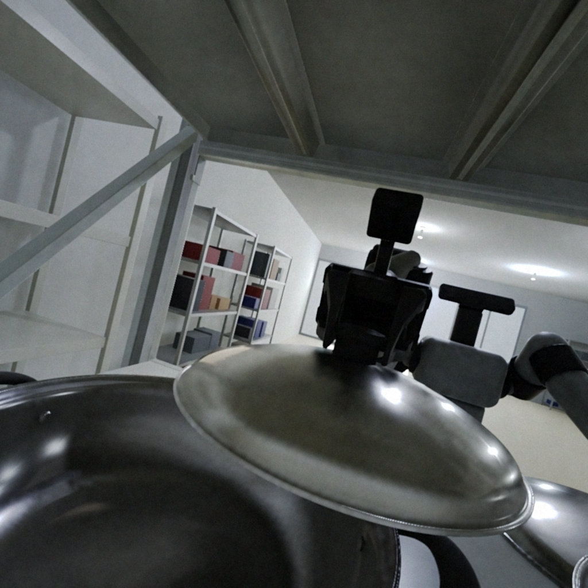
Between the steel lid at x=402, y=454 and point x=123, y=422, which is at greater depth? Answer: Of the two, the steel lid at x=402, y=454 and point x=123, y=422, the farther is point x=123, y=422.
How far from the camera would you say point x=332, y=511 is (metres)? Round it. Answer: The photo places point x=332, y=511 at a depth of 0.23 metres.
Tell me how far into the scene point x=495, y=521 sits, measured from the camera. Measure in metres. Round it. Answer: The z-distance from the camera to point x=495, y=521 is 0.15 metres.
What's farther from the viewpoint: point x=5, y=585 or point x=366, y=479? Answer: Comparing how far point x=5, y=585 and point x=366, y=479 are from the camera, the farther is point x=5, y=585.
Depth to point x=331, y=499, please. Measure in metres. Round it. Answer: Looking through the camera, point x=331, y=499 is about 0.14 metres away.
